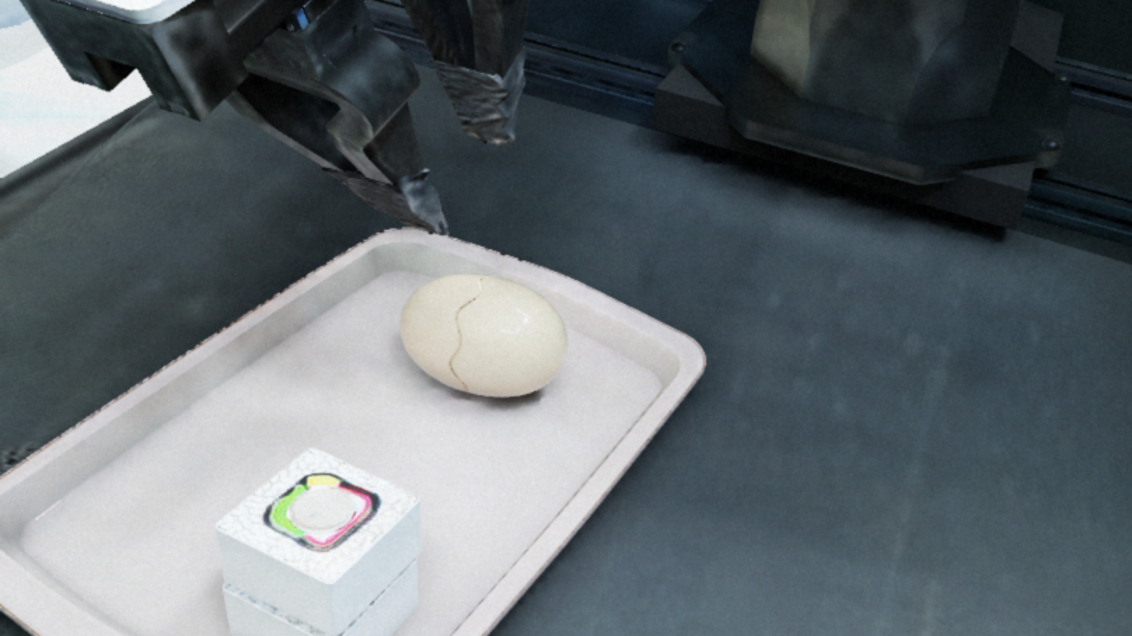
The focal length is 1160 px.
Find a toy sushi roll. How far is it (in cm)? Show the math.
Location: (317, 537)
Edge pixels: (243, 500), (397, 577)
Apparent span = √((397 - 243)² + (577 - 500)²) = 172 px
Actual span ≈ 4.4 cm
Distance from the camera = focal length × actual span / apparent span = 1160 × 4.4 / 172 = 29.7 cm
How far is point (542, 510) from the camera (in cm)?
37.4
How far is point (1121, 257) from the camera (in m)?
0.571
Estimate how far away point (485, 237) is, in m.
0.498
